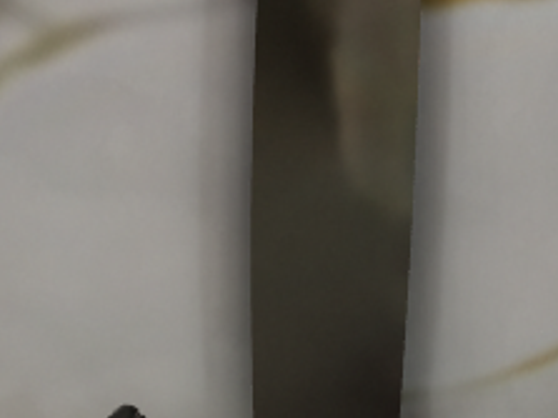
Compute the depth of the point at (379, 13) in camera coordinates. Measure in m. Approx. 0.119 m.
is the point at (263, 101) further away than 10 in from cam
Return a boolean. False
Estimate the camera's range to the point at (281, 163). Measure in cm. Approx. 12.7 cm.
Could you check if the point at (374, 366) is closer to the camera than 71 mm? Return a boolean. False
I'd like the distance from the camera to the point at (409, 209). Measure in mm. Approx. 126 mm.
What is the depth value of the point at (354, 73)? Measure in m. Approx. 0.122 m.
